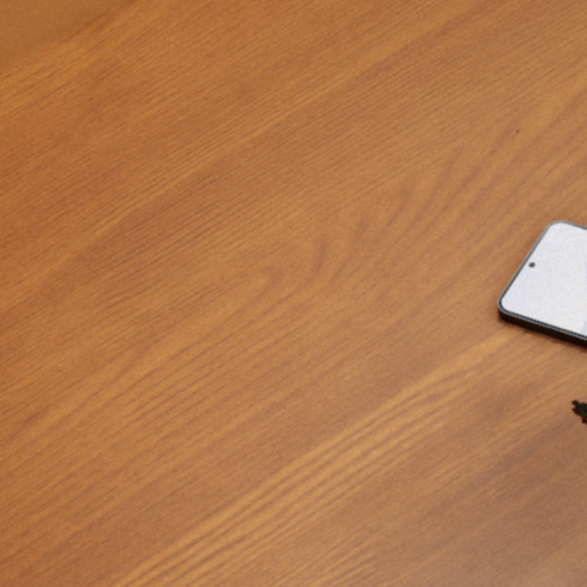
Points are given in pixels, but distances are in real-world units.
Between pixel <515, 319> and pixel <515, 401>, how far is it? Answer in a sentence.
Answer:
The 3D distance between pixel <515, 401> and pixel <515, 319> comes to 0.05 m.
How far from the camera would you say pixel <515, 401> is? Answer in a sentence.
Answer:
Pixel <515, 401> sits 1.36 m from the camera.
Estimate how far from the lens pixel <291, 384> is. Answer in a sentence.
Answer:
In camera coordinates, pixel <291, 384> has a depth of 1.39 m.
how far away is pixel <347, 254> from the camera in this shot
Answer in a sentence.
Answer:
Pixel <347, 254> is at a depth of 1.45 m.
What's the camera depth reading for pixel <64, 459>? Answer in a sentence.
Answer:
Pixel <64, 459> lies at roughly 1.37 m from the camera.
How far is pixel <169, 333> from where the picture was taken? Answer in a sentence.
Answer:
Along the camera's viewing axis, pixel <169, 333> is 1.42 m out.
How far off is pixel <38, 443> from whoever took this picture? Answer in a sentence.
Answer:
Judging by eye, pixel <38, 443> is 1.38 m from the camera.
